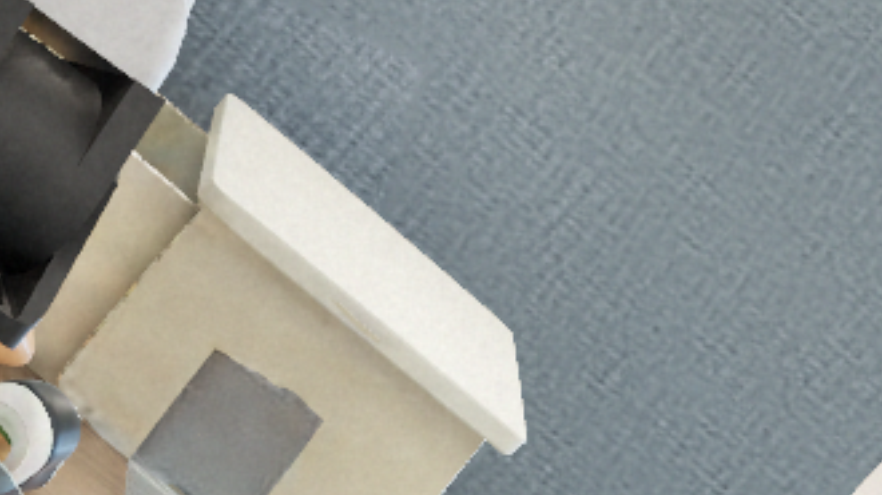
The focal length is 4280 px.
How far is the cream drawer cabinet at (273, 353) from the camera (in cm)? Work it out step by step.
Actual size: about 13.6 cm
Endpoints: (157, 257), (440, 493)
Apparent size = sqrt((440 - 157)^2 + (493 - 257)^2) = 368 px
Distance = focal length * actual size / apparent size = 4280 * 13.6 / 368 = 158.2 cm
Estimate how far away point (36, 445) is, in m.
1.422
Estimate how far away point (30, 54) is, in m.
1.263
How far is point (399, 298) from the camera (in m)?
1.601
